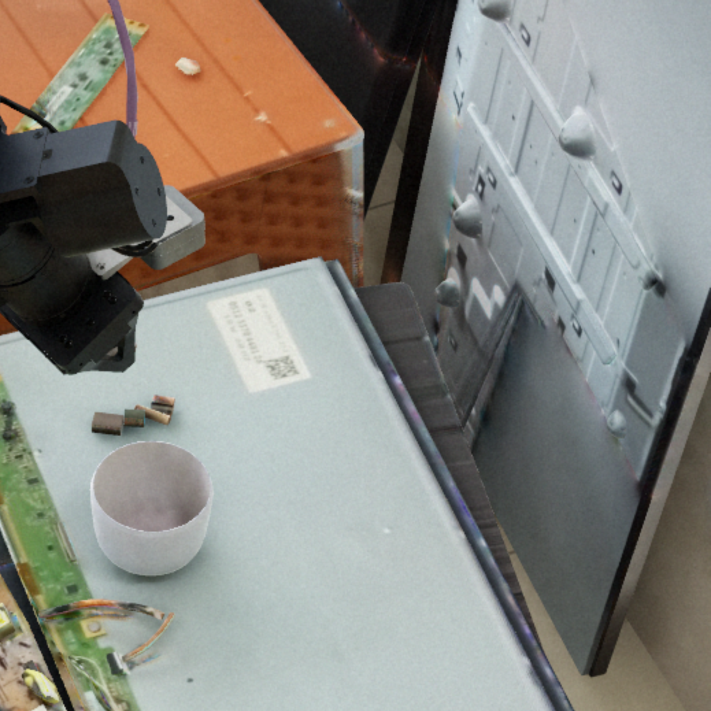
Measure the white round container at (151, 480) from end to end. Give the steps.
True span ~ 8.9 cm
Edges: (152, 441), (152, 575)
Apparent span = 575 - 441 = 134 px
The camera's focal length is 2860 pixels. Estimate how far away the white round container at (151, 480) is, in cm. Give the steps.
Distance = focal length * true span / apparent span = 2860 * 8.9 / 134 = 190.0 cm
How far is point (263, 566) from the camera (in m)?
1.89
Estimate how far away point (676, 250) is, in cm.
197.7
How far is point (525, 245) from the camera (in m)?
2.22
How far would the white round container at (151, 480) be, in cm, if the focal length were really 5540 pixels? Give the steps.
Distance = focal length * true span / apparent span = 5540 * 8.9 / 134 = 368.0 cm
